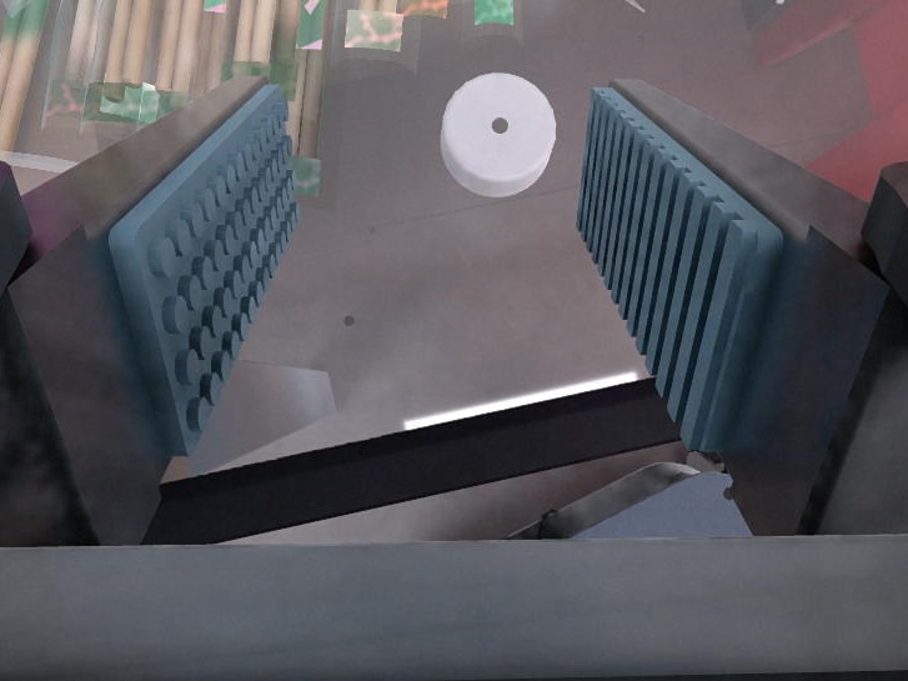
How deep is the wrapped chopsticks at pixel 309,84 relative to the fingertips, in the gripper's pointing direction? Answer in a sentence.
Ignoring sideways offset, the wrapped chopsticks at pixel 309,84 are ahead of the fingertips along the gripper's axis by 0.083m.
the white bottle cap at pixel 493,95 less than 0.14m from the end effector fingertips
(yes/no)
Yes
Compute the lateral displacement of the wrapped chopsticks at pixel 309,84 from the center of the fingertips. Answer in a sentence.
To be in line with the wrapped chopsticks at pixel 309,84, the fingertips should slide 0.033m left.
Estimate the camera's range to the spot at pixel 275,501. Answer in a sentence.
In this image, the depth of the spot at pixel 275,501 is roughly 0.168m.
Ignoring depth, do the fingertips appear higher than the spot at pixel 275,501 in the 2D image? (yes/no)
Yes.
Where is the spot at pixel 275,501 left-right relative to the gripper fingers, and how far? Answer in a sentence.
The TCP must translate sideways to align with the spot at pixel 275,501, by 0.041m left.
